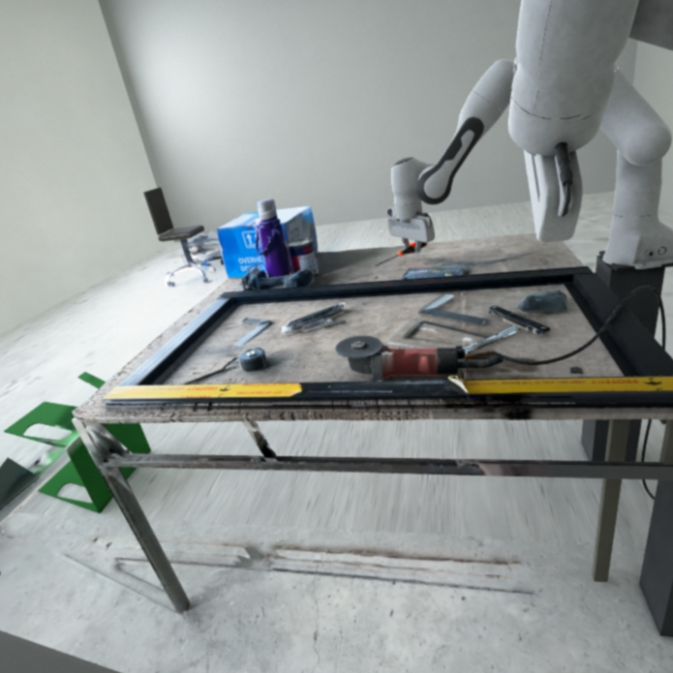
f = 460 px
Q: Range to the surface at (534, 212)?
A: 1.7 feet
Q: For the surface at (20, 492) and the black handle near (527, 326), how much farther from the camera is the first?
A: 3.2 feet
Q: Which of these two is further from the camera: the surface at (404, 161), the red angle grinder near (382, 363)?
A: the surface at (404, 161)
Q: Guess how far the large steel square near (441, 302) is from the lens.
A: 4.2 feet
